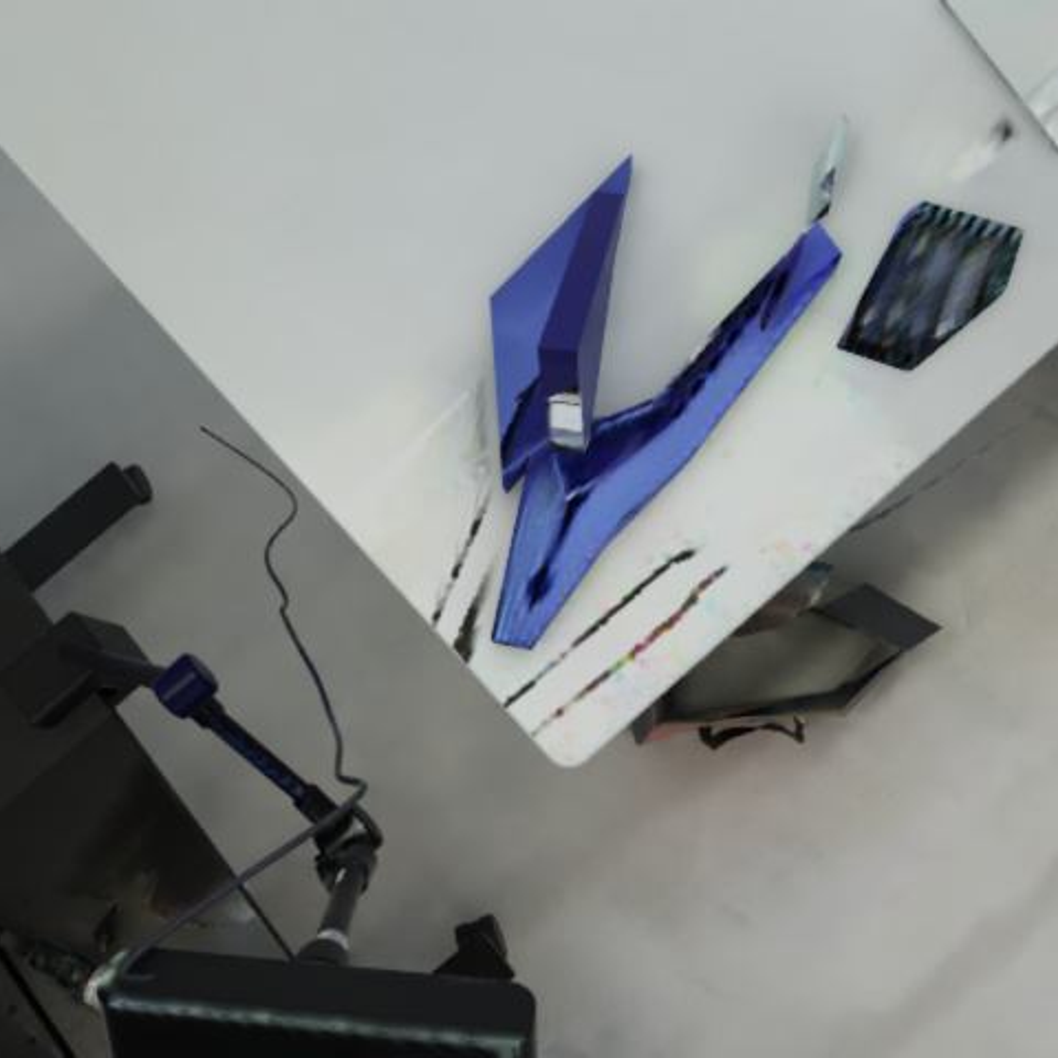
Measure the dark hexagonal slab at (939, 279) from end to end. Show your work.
Actual size: about 11.5 cm
Edges: (896, 367), (973, 213)
Size in the image = sqrt((973 - 896)^2 + (367 - 213)^2) = 172 px
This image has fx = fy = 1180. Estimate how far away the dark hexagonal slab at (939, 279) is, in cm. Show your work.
Distance from the camera = focal length * actual size / size in the image = 1180 * 11.5 / 172 = 78.9 cm
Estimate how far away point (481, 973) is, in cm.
143.4
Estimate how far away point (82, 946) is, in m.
0.837
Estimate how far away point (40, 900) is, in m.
0.848
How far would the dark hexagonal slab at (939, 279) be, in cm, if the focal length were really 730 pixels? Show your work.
Distance from the camera = focal length * actual size / size in the image = 730 * 11.5 / 172 = 48.8 cm
